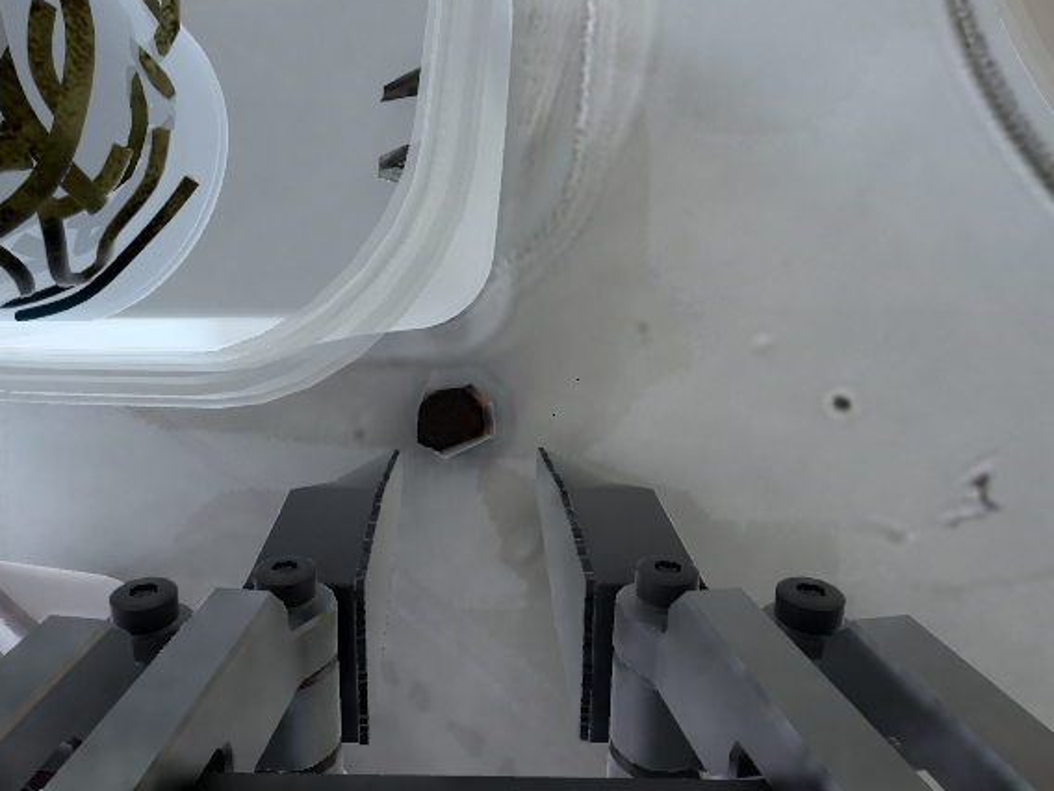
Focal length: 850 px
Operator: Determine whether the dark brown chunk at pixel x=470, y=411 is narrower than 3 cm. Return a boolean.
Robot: True
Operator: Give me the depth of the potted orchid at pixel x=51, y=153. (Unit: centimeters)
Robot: 13.6 cm
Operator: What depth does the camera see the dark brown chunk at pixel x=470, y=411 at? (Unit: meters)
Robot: 0.171 m
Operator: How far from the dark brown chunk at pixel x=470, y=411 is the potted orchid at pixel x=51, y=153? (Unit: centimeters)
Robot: 8.7 cm
